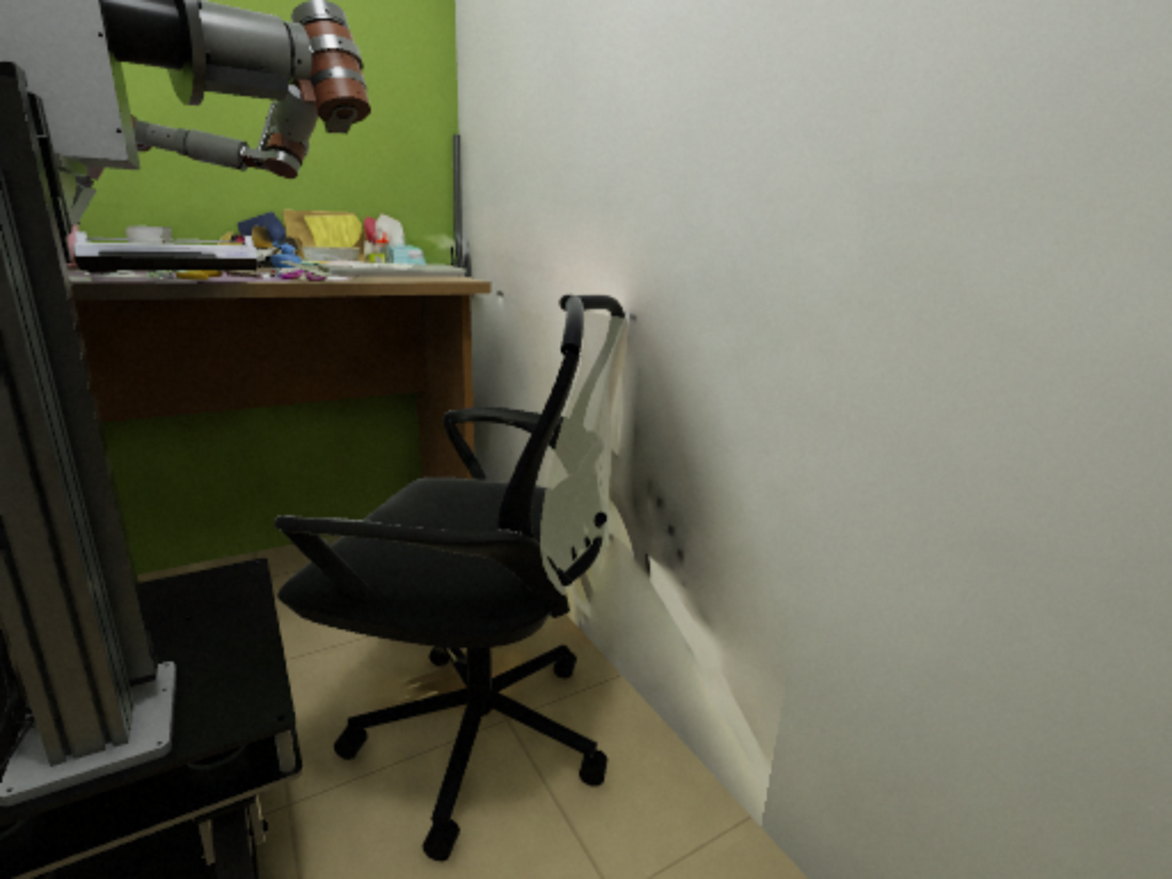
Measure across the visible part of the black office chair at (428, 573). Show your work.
Real span ≈ 48.4 cm
Endpoints: (302, 568), (576, 579)
Apparent span = √((576 - 302)² + (579 - 568)²) = 274 px
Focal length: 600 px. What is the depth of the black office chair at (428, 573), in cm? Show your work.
Distance from the camera = focal length × real span / apparent span = 600 × 48.4 / 274 = 106.0 cm
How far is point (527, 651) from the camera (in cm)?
160.7
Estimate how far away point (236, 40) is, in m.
0.851
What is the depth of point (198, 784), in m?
0.858
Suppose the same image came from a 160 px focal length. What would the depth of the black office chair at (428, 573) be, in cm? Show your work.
Distance from the camera = focal length × real span / apparent span = 160 × 48.4 / 274 = 28.3 cm
